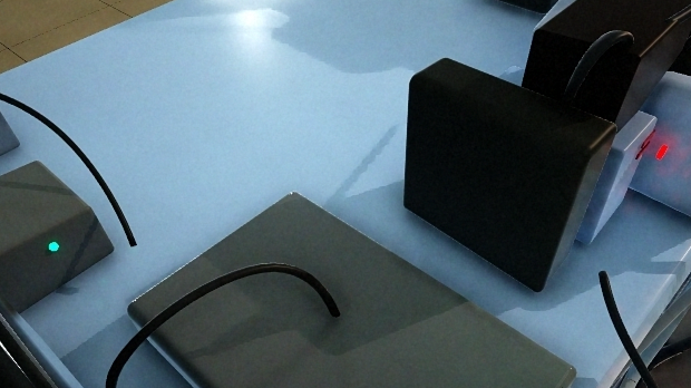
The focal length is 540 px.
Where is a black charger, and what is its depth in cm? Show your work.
Location: (471, 149)
Edge pixels: (405, 141), (585, 211)
Size in the image = √((585 - 405)² + (211 - 141)²) = 193 px
Real size ≈ 9.2 cm
Distance from the camera = focal length × real size / size in the image = 540 × 9.2 / 193 = 25.7 cm
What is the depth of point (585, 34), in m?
0.225
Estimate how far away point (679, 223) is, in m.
0.293
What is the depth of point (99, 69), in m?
0.433
